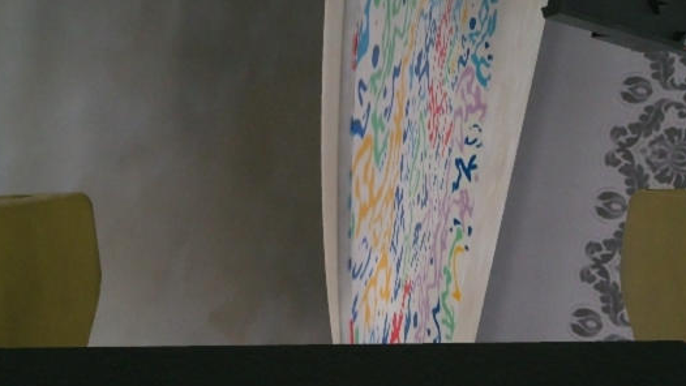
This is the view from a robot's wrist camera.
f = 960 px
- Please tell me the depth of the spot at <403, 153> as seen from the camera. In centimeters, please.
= 24
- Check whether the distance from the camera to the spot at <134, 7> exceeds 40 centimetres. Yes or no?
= No.
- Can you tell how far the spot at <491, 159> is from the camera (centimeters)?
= 42
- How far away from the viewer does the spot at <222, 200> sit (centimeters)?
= 22
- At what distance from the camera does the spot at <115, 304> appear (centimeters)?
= 19
